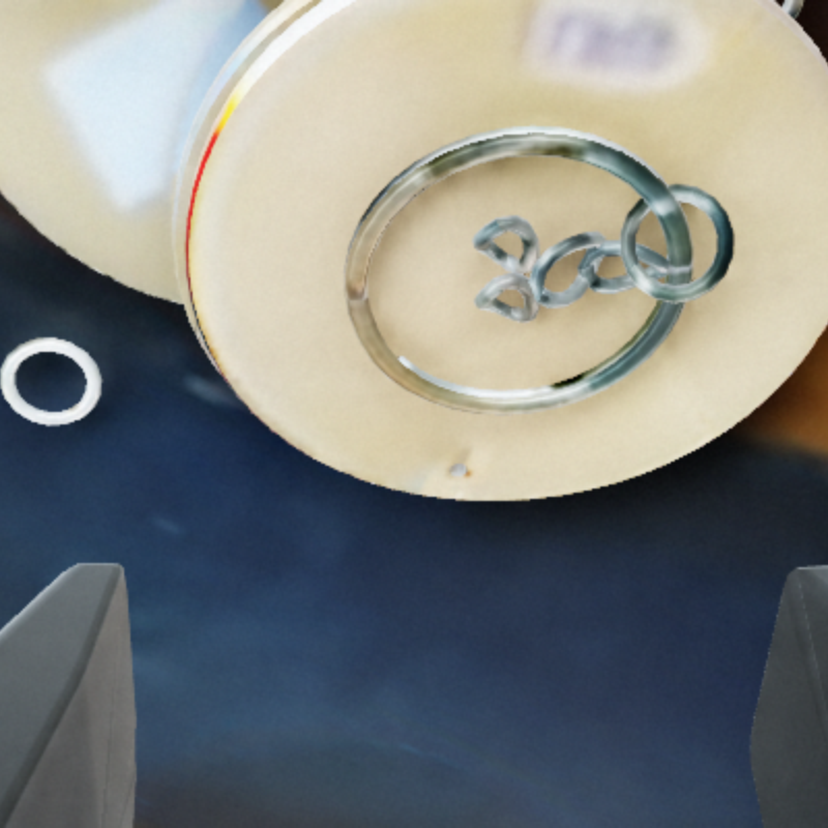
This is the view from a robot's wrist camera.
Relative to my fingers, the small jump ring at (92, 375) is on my left.
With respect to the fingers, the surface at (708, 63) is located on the right.
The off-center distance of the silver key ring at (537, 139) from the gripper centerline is 0.3 inches to the right.
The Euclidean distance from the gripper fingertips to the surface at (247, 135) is 1.6 inches.
